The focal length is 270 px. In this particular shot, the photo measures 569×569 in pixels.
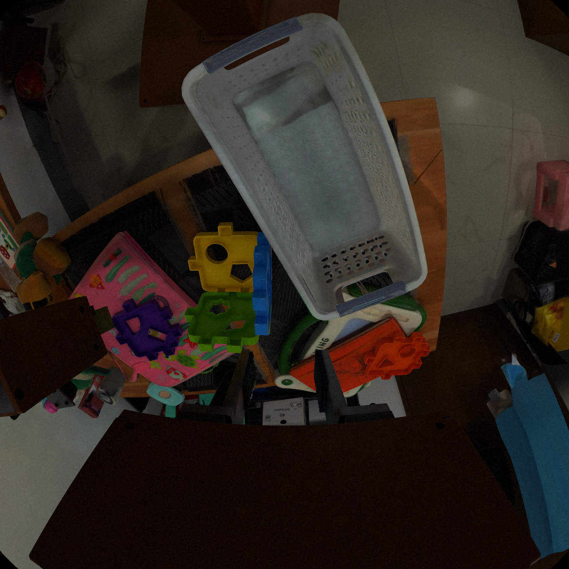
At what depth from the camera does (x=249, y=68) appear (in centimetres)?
18.3

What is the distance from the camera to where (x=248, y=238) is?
0.363m

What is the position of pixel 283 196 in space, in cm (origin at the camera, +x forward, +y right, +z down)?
(32.5, -0.1, -11.1)

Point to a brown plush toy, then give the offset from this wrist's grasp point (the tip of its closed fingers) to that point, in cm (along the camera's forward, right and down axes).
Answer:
(49, 257), offset (13.9, -39.6, -10.4)

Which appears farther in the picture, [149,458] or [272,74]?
[272,74]

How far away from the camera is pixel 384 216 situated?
312 millimetres

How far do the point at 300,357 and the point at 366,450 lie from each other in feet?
1.292

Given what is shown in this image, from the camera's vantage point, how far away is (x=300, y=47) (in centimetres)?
17.5

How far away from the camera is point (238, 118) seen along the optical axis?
10.18 inches

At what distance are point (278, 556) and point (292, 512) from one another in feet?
0.055

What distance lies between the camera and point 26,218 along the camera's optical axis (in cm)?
32.1

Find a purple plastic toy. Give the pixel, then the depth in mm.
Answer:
(149,320), 405 mm

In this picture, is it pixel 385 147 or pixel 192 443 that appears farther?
pixel 385 147

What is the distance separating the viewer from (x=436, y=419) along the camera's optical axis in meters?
0.098

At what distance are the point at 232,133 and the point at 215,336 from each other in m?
0.236

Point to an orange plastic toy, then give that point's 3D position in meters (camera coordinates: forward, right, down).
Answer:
(398, 368), at (0.471, 0.222, 0.162)

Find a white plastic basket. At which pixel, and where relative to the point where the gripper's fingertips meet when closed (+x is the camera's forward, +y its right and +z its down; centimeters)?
(296, 138), offset (9.4, 1.4, -23.1)

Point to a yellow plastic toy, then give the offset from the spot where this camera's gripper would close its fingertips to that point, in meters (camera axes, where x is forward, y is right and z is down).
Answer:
(231, 290), offset (0.212, -0.081, -0.049)

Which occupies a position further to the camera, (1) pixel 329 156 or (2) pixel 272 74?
(1) pixel 329 156

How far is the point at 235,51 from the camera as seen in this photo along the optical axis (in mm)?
139

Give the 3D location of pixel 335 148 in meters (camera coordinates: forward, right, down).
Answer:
(0.291, 0.061, -0.163)

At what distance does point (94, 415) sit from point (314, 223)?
699 millimetres
